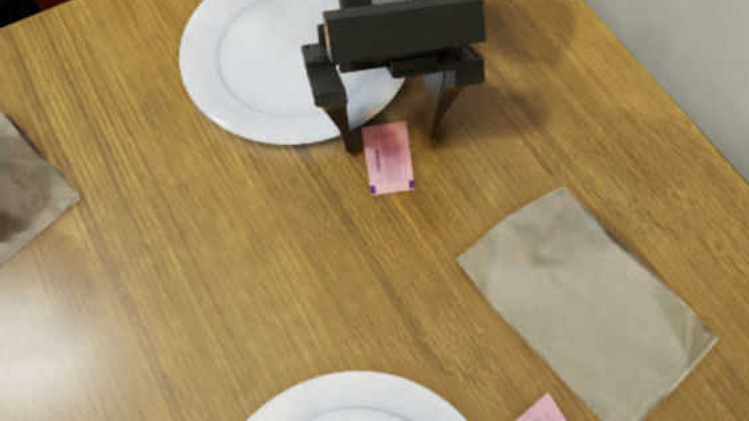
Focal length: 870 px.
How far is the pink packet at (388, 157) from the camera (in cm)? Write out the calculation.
Actual size: about 3.4 cm
Edges: (366, 161), (410, 155)
Apparent size = sqrt((410 - 366)^2 + (161 - 155)^2) = 44 px
Distance = focal length * actual size / apparent size = 870 * 3.4 / 44 = 67.2 cm
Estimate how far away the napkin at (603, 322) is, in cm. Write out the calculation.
Actual size: about 16.2 cm
Edges: (501, 220), (671, 390)
Apparent size = sqrt((671 - 501)^2 + (390 - 220)^2) = 240 px
Distance = focal length * actual size / apparent size = 870 * 16.2 / 240 = 58.7 cm
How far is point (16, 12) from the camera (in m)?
1.011
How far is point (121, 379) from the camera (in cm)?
57.3
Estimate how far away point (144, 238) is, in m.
0.626
